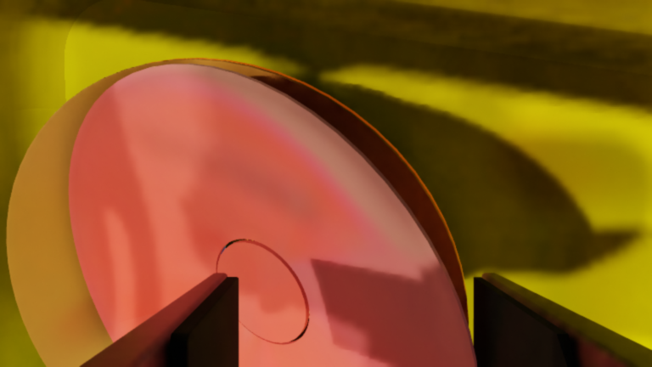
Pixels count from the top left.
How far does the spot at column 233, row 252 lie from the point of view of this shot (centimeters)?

18.8 centimeters.

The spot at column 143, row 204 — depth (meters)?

0.196 meters.

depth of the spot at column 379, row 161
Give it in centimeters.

16.7 centimeters.

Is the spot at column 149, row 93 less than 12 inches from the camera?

Yes.

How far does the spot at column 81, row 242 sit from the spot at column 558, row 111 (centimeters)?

19.5 centimeters.

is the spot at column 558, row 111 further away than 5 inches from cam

Yes.

